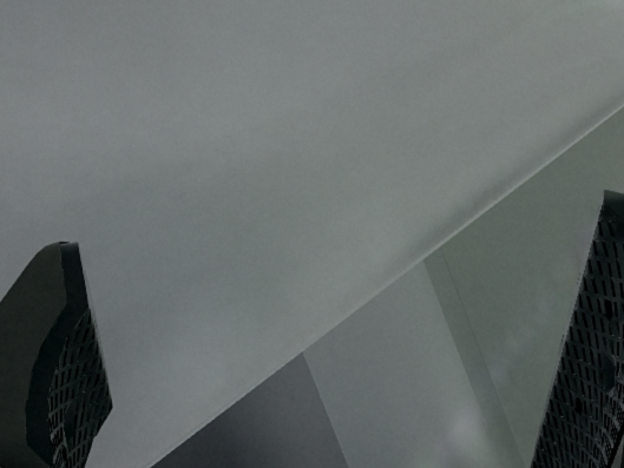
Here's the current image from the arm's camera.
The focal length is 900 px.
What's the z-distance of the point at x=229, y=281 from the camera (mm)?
It's 232 millimetres away.
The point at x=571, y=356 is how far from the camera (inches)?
I'd estimate 4.5 inches.
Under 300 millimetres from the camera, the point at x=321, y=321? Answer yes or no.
Yes
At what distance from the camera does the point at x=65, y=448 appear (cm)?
11.0 centimetres.
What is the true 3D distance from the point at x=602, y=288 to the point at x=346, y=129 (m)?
~0.211 metres
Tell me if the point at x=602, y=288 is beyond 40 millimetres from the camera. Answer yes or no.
Yes
